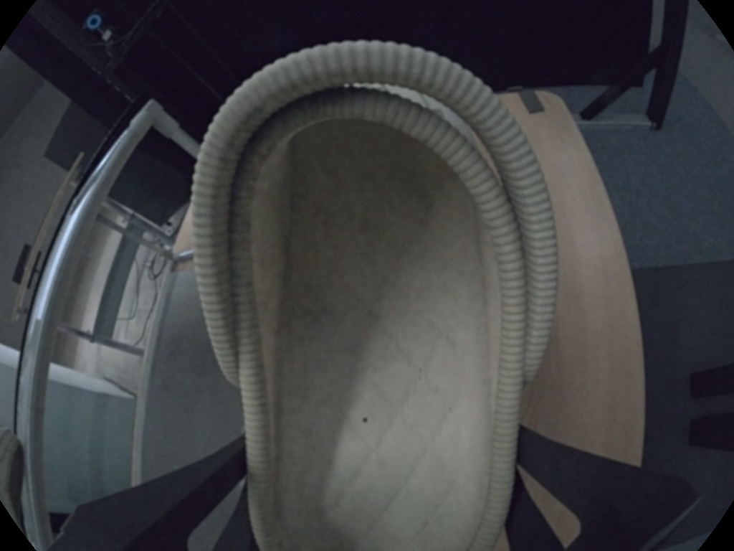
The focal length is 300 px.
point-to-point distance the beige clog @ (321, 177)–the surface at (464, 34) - 120 cm
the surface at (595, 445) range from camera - 13 cm
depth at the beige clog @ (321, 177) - 14 cm
